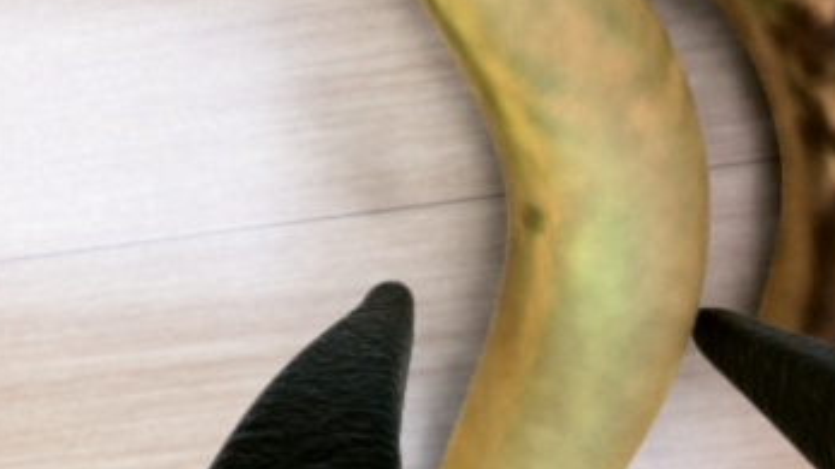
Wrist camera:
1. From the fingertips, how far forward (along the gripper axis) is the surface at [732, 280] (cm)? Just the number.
1.7
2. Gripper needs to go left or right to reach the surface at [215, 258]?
left
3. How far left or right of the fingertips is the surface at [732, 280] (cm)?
right: 4.4
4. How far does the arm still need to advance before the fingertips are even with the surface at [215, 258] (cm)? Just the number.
1.8
